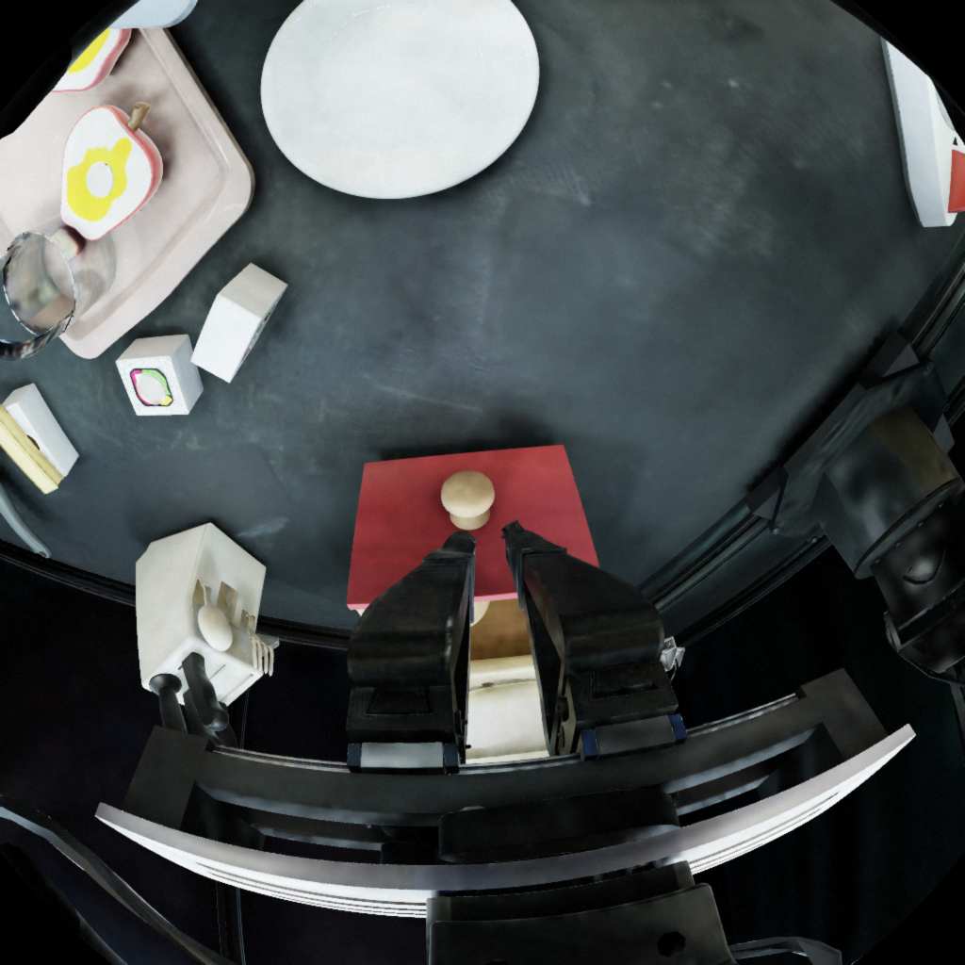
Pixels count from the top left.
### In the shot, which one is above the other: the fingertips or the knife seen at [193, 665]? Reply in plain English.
The fingertips appear above the knife seen at [193, 665] in the shot.

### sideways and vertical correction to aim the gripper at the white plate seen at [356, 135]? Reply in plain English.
To line the gripper up with the white plate seen at [356, 135], it should move 4.7 cm left and 14.9 cm up.

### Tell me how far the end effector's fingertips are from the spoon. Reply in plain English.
Distance from the fingertips to the spoon: 19.8 cm.

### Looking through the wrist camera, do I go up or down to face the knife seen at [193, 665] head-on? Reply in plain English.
To line up on the knife seen at [193, 665], the camera view shows the gripper should go down.

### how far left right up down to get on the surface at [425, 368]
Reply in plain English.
The planar move that aligns the end effector with the surface at [425, 368] is 2.6 cm left and 4.2 cm up.

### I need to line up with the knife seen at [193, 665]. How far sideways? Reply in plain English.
The off-center distance of the knife seen at [193, 665] from the gripper centerline is 18.0 cm left.

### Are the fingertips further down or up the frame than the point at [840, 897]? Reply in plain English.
In the frame, the fingertips appear further up.

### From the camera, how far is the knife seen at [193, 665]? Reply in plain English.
The depth at the knife seen at [193, 665] is 19.8 cm.

